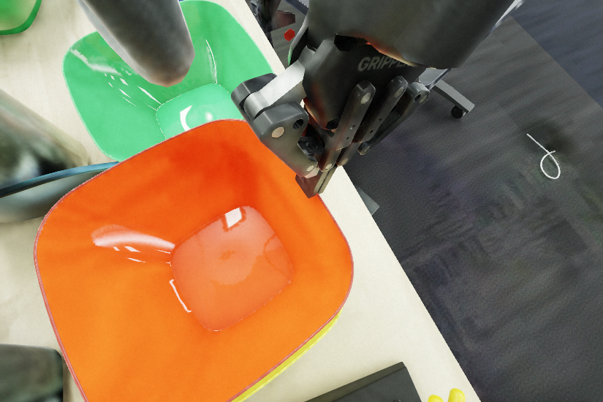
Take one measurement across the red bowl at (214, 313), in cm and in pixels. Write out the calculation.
Physical size: about 20.2 cm
Edge pixels: (120, 162), (254, 385)
Size in pixels = sqrt((254 - 120)^2 + (385 - 162)^2) = 260 px
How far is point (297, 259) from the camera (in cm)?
26.0
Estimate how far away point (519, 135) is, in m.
1.46
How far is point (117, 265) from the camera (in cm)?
22.6
